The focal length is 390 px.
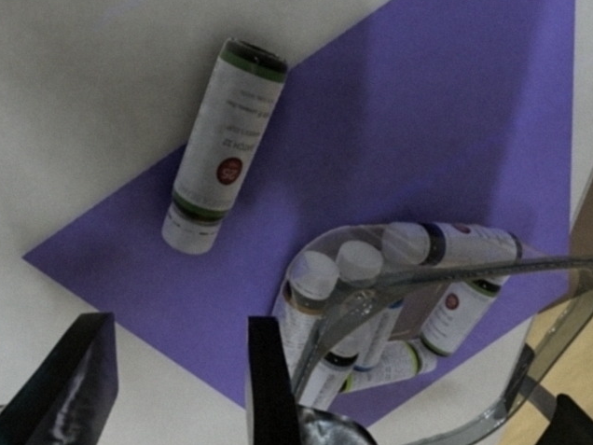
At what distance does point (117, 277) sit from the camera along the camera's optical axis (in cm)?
16.9

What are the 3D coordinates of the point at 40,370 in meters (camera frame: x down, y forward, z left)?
(0.026, 0.067, 0.046)

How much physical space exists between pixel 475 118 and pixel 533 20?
0.047 m

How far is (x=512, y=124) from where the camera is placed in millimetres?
221

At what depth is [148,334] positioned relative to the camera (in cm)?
19.8

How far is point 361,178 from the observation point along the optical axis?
7.75 inches

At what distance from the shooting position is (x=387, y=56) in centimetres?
16.2

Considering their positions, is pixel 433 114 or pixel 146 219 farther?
pixel 433 114

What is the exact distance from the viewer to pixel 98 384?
0.077m

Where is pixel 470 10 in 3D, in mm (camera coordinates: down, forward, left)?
(-89, 166, -71)

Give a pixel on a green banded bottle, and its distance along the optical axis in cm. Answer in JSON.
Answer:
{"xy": [223, 137], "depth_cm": 12.6}

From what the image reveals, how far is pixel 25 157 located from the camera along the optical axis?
123 millimetres

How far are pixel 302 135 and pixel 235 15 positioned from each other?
0.057 meters

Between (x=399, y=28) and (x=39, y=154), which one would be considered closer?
(x=39, y=154)

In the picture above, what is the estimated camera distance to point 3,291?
0.150m

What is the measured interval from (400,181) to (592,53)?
0.119 m

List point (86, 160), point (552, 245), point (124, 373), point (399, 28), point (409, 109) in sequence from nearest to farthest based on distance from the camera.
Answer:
point (86, 160), point (399, 28), point (409, 109), point (124, 373), point (552, 245)
